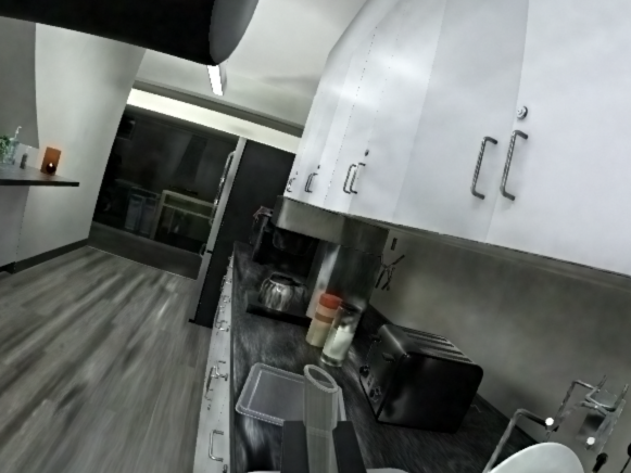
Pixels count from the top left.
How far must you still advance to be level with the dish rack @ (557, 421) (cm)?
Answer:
5.5
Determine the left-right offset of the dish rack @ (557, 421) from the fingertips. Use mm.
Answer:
right: 142
